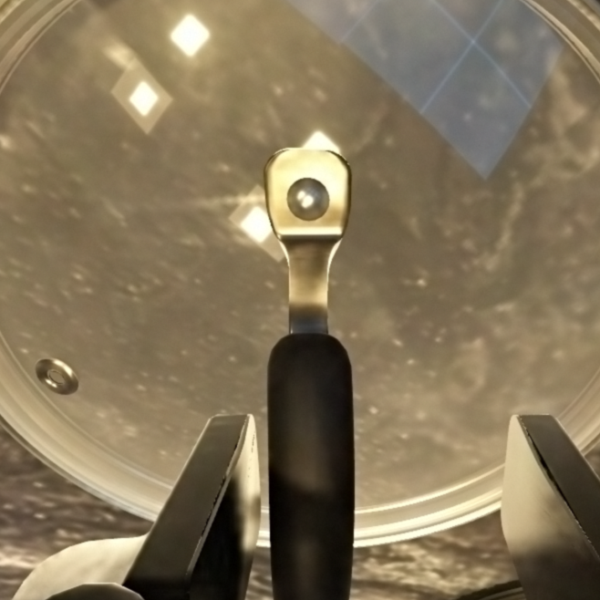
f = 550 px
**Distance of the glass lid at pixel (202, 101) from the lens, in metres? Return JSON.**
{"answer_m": 0.091}

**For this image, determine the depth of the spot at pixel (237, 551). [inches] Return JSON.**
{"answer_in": 2.6}

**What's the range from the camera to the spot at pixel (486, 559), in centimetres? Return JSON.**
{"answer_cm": 19.8}

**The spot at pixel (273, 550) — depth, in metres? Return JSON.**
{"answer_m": 0.075}

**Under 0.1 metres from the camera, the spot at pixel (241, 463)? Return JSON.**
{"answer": true}

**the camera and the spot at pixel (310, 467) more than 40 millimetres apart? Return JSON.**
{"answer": true}

